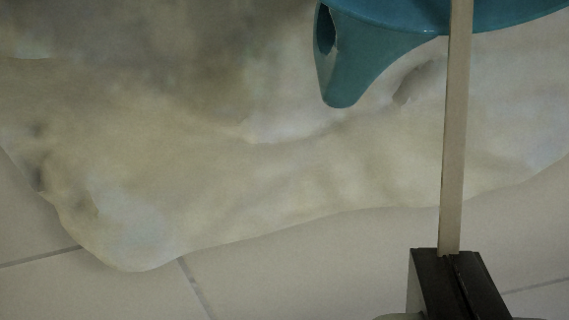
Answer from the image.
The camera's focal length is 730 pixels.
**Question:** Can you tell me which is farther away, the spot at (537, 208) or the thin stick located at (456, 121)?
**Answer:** The spot at (537, 208)

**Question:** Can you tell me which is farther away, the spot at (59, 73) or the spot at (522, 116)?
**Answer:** The spot at (522, 116)

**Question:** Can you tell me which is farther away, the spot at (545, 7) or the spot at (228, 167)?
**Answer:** The spot at (228, 167)

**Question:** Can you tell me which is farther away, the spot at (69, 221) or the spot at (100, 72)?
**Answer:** The spot at (69, 221)

